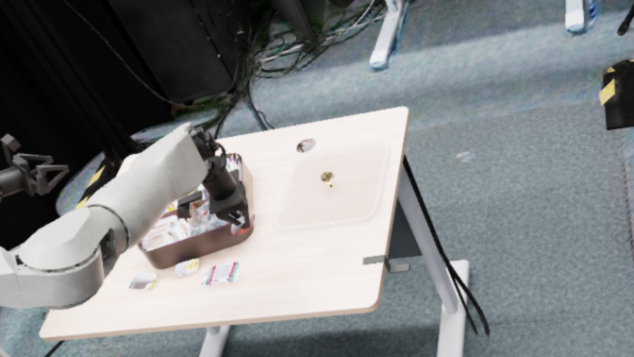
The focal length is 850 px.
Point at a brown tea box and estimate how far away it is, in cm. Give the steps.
Position in the image: (213, 236)
Edge pixels: (144, 256), (249, 236)
Apparent span = sqrt((249 - 144)**2 + (256 - 236)**2) = 107 px
Actual span ~ 23.6 cm
Depth = focal length * actual span / apparent span = 850 * 23.6 / 107 = 187.5 cm
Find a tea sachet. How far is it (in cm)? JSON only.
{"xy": [231, 276], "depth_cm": 178.2}
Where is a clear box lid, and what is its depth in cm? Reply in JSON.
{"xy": [340, 199], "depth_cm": 183.5}
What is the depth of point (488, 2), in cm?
335.0
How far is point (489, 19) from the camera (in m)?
3.263
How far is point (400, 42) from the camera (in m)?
3.363
